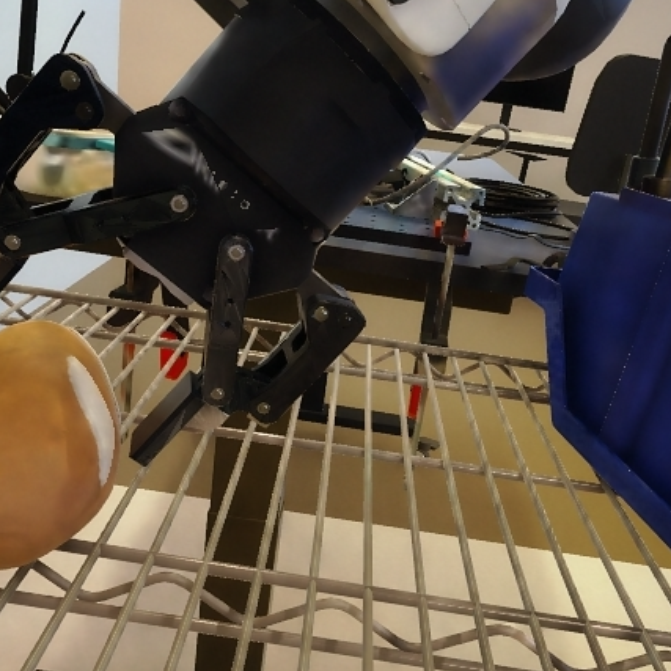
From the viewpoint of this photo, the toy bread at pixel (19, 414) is 224 mm away.
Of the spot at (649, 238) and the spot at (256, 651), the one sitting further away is the spot at (256, 651).
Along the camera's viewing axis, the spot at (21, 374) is 239 mm out.
